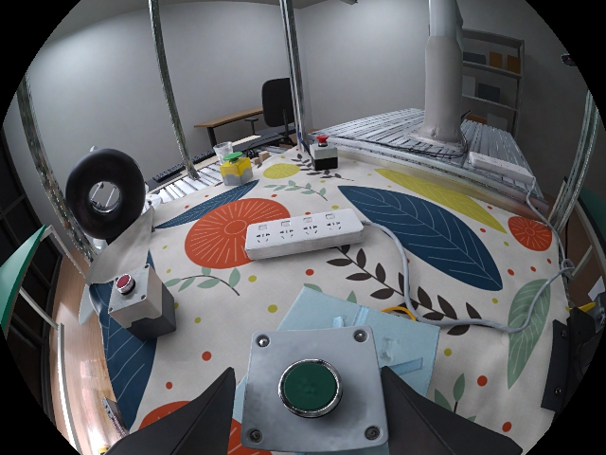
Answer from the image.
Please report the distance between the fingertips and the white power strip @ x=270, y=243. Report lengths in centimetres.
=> 27.9 cm.
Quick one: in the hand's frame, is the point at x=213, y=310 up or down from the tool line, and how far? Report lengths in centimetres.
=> 3.6 cm down.
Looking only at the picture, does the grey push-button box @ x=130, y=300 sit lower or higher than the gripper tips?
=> Higher.
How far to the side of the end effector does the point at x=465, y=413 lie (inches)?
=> 7.0 in right.
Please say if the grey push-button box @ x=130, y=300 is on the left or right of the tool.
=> Left.
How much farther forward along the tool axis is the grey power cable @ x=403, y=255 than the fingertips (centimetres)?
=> 22.0 cm.
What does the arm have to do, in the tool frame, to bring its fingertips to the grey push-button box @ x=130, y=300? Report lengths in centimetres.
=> 22.8 cm left, 1.1 cm down and 12.3 cm forward.
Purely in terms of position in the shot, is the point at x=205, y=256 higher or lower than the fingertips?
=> Higher.
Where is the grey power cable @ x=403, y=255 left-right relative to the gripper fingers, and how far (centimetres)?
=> 15.3 cm right.
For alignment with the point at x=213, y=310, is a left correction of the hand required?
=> Yes.
